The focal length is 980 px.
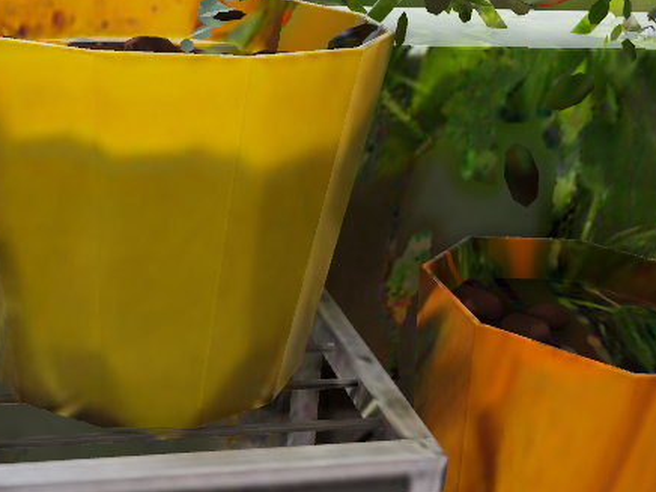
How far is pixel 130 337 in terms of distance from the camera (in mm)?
383

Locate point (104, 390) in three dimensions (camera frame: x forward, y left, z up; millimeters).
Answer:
(394, 91, -59)

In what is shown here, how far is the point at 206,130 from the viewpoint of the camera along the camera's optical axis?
34.4 cm

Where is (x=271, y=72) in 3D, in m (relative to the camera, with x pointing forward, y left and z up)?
(0.343, 0.020, 0.061)

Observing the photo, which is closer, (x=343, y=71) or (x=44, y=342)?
(x=343, y=71)

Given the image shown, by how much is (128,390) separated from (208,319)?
4.6 cm

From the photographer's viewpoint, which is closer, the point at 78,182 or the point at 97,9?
the point at 78,182

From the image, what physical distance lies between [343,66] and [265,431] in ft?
0.522

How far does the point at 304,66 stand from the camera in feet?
1.158

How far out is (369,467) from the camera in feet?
1.320

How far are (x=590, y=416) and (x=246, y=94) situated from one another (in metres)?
0.222

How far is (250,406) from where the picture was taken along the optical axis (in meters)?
0.430

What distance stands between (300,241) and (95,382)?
0.101m

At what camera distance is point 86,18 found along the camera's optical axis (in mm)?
499

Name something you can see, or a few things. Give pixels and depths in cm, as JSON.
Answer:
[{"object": "yellow pot", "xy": [214, 250], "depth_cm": 37.0}]

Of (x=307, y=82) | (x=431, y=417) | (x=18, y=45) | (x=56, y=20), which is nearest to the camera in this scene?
(x=18, y=45)

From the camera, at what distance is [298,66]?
35.1 centimetres

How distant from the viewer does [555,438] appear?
46.7 centimetres
